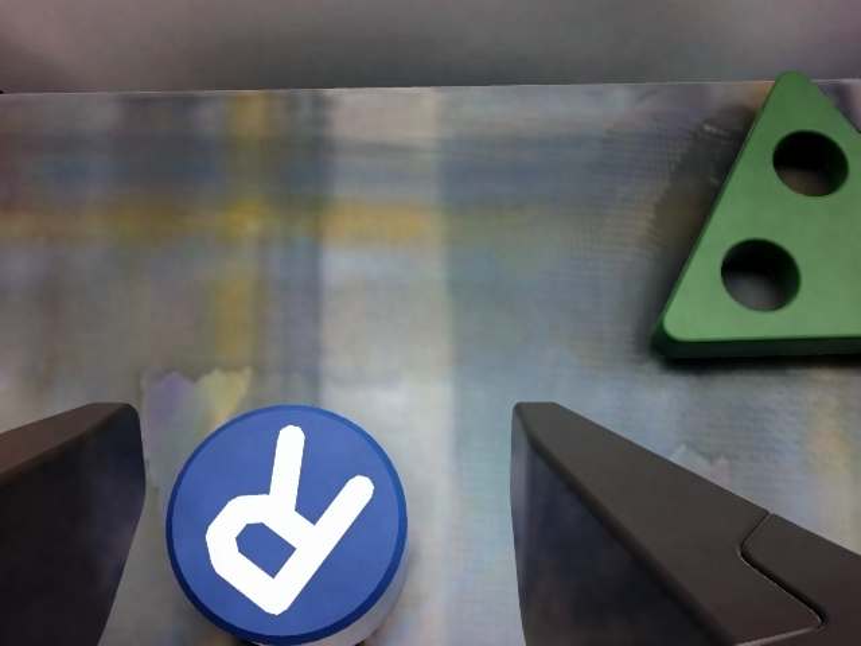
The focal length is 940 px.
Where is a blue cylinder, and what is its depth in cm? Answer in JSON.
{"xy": [272, 502], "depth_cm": 11.0}
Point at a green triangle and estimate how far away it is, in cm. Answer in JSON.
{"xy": [697, 306], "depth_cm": 14.2}
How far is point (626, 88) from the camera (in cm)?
16.7
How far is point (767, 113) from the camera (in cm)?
15.4
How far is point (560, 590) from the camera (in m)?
0.068
